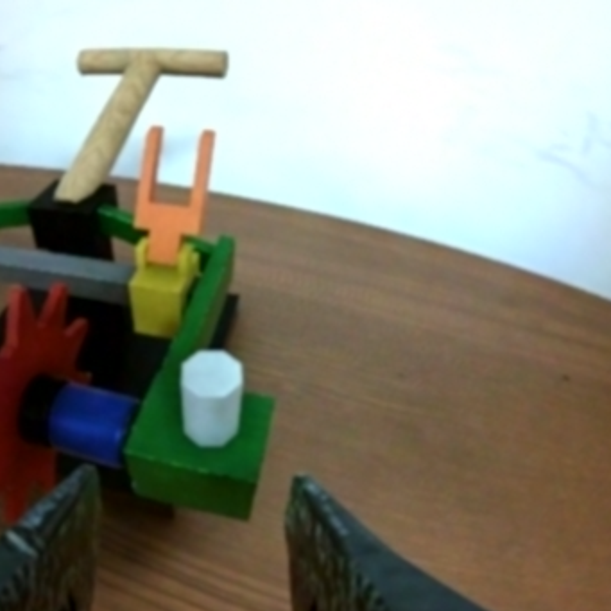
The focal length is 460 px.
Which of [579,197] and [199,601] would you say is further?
[579,197]

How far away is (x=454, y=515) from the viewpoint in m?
0.255

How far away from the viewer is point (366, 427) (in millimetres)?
295

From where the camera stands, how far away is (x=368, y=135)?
17.03 inches

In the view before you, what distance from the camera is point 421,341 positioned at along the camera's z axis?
0.367 m

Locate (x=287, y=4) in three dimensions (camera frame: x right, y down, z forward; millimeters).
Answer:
(-4, -277, 361)

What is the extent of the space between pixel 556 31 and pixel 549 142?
110 mm

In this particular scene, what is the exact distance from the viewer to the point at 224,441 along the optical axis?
11.4 cm

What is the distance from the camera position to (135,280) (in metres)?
0.161

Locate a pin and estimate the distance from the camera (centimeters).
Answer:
(215,400), 10.0 centimeters

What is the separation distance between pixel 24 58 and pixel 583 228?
662 millimetres

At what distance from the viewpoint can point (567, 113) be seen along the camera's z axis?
0.372 m

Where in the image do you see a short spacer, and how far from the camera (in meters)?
(83,434), 0.116 meters

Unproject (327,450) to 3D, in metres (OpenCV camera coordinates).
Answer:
(0.015, 0.090, 0.277)

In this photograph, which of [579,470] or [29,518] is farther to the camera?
[579,470]

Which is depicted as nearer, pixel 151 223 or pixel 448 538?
pixel 151 223

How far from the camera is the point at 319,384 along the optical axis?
31.6cm

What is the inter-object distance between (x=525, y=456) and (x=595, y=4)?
38.8 cm

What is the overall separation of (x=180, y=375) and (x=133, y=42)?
421mm
